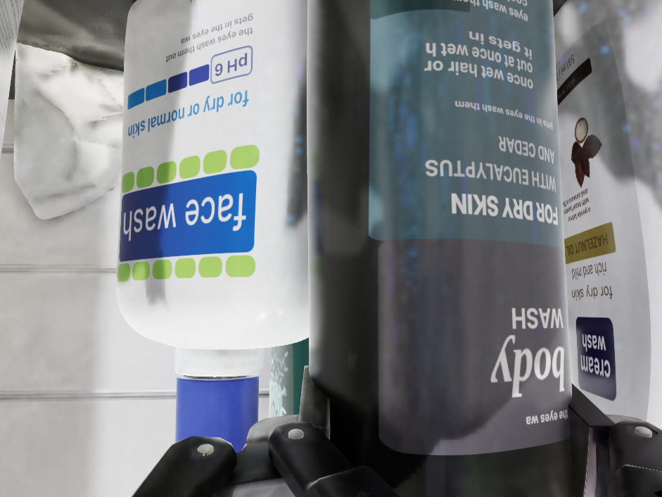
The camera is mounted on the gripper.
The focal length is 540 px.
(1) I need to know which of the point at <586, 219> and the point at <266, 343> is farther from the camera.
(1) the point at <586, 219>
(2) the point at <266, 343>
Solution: (1) the point at <586, 219>
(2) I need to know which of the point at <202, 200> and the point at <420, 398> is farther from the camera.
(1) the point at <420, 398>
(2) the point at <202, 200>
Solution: (2) the point at <202, 200>
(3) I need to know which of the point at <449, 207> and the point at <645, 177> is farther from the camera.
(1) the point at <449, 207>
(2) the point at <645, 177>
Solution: (2) the point at <645, 177>
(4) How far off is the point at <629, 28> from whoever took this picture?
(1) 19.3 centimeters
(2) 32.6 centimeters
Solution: (1) 19.3 centimeters
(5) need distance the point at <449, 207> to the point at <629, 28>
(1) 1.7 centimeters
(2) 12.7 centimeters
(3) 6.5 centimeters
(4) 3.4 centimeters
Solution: (2) 12.7 centimeters
